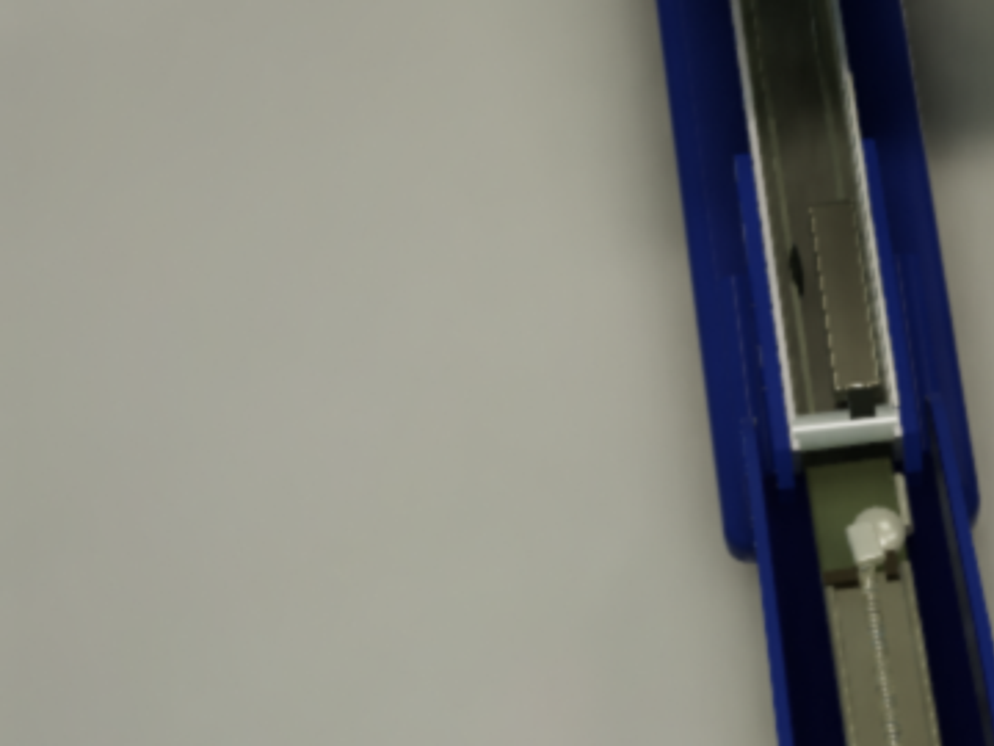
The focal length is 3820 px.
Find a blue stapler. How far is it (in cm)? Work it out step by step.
Pixel: (887, 520)
Opposite edges: (715, 477), (971, 436)
Size in the image = √((971 − 715)² + (477 − 436)²) = 259 px
True size ≈ 3.6 cm
Depth = focal length × true size / size in the image = 3820 × 3.6 / 259 = 53.1 cm
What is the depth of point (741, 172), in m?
0.529
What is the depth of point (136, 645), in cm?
52.9
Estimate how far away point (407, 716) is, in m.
0.525
